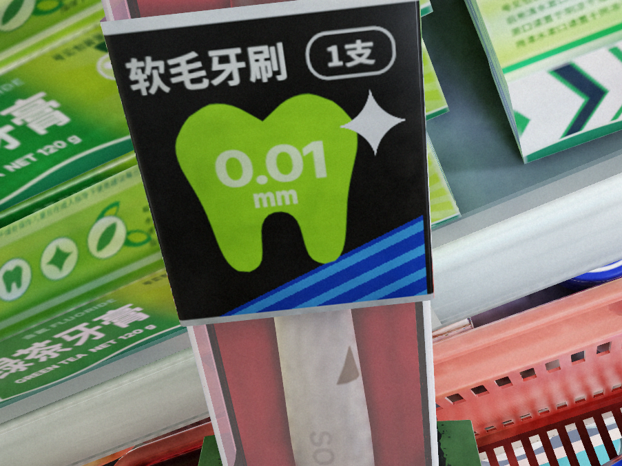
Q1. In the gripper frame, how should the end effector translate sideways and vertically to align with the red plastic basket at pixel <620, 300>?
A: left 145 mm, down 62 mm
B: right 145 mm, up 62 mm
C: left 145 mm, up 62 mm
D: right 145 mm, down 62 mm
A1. D

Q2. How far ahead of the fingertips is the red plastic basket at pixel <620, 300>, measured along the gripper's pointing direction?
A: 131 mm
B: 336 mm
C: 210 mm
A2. C

